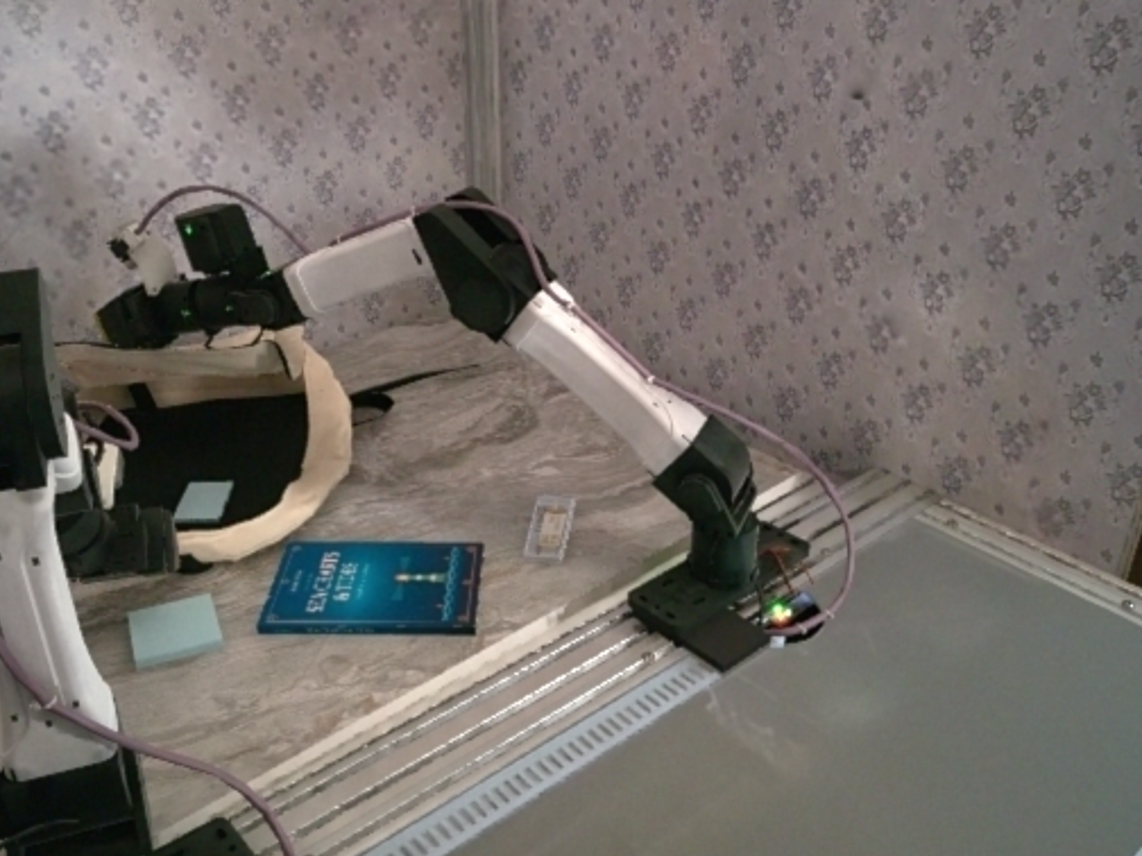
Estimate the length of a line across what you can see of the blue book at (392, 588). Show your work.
Actual size ≈ 20.5 cm
Edge pixels: (269, 588), (479, 588)
Apparent size = 479 - 269 = 210 px
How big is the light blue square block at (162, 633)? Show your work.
Actual size ≈ 7.7 cm
Edge pixels: (131, 641), (217, 620)
Apparent size = √((217 - 131)² + (641 - 620)²) = 89 px
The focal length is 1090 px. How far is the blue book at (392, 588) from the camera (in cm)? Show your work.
Distance from the camera = focal length × actual size / apparent size = 1090 × 20.5 / 210 = 106.4 cm
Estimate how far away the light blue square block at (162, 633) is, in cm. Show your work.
Distance from the camera = focal length × actual size / apparent size = 1090 × 7.7 / 89 = 94.3 cm
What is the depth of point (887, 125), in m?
1.13
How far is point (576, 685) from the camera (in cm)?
95.3
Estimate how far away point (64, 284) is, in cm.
133.3
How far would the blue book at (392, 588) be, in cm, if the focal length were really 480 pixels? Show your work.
Distance from the camera = focal length × actual size / apparent size = 480 × 20.5 / 210 = 46.9 cm
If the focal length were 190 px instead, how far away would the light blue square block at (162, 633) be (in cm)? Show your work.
Distance from the camera = focal length × actual size / apparent size = 190 × 7.7 / 89 = 16.4 cm
